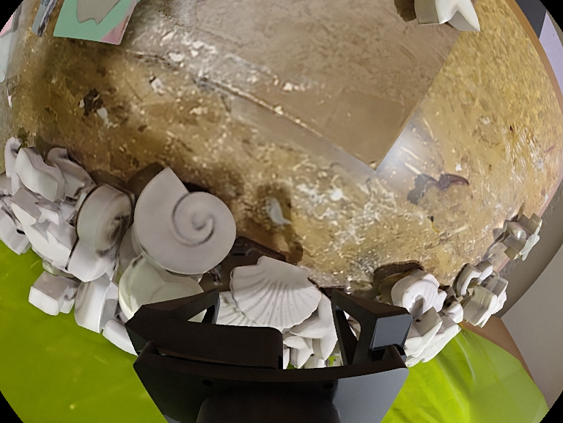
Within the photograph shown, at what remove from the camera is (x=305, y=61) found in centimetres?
11.9

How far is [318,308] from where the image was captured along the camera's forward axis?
19.1 cm

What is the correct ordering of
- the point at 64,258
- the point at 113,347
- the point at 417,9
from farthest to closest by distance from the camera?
the point at 113,347, the point at 64,258, the point at 417,9

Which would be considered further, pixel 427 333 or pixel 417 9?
pixel 427 333

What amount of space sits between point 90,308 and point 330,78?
251mm

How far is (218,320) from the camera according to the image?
182 millimetres

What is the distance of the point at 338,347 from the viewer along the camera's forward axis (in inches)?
9.89

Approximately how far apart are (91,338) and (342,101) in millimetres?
321

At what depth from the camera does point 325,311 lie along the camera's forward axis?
190 millimetres

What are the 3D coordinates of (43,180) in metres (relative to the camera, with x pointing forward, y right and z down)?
(0.109, -0.186, -0.024)

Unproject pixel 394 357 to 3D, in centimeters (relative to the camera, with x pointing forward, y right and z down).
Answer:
(6.5, 4.1, 5.3)

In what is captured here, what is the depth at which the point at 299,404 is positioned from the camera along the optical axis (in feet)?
0.179

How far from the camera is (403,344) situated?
3.53 inches

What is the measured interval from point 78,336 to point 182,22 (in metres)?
0.303

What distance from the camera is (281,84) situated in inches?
4.97

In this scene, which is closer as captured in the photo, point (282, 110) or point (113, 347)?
point (282, 110)

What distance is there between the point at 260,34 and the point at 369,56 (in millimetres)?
69
